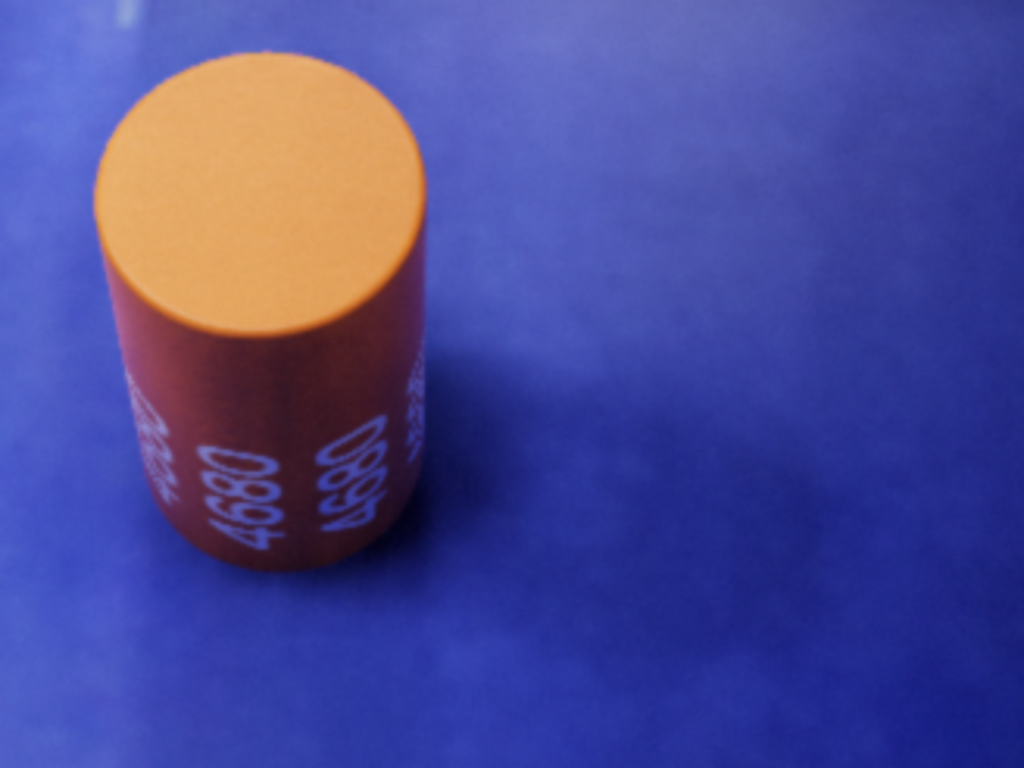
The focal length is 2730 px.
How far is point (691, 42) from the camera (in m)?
0.452
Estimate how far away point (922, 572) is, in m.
0.411
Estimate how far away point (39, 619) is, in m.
0.420
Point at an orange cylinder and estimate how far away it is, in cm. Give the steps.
Pixel: (323, 379)
Opposite edges: (116, 313), (423, 313)
Size in pixels = 423 - 116 = 307 px
True size ~ 4.2 cm
Distance from the camera = focal length * true size / size in pixels = 2730 * 4.2 / 307 = 37.3 cm
